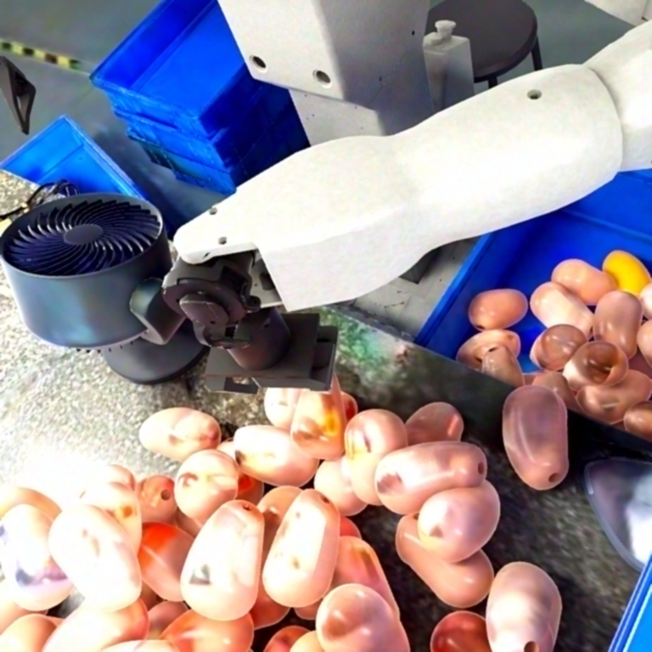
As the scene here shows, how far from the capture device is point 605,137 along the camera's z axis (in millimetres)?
481

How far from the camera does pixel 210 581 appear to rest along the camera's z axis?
0.63 metres

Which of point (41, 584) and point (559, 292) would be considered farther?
point (559, 292)

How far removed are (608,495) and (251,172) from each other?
148.0 cm

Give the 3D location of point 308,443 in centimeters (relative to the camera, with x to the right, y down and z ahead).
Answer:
(-2.0, 13.3, 76.0)

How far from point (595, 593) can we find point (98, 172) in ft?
6.53

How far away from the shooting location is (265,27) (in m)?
0.93

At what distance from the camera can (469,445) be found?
0.71 metres

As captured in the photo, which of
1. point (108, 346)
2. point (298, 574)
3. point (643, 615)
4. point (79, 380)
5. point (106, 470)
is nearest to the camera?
point (643, 615)

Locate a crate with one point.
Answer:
[221, 148]

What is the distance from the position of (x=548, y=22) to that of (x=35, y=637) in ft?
7.27

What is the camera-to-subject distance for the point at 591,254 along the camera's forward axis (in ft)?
4.03

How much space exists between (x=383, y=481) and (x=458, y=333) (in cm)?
51.9

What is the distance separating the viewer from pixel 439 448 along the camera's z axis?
2.312 ft

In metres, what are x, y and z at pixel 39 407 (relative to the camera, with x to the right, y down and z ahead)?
(-0.433, 0.124, 1.011)

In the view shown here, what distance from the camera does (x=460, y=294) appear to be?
1.10 m

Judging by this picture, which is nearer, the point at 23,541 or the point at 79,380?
the point at 23,541

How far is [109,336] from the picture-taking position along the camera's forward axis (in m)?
0.81

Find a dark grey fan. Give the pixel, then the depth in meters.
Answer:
[68,245], 0.813 meters
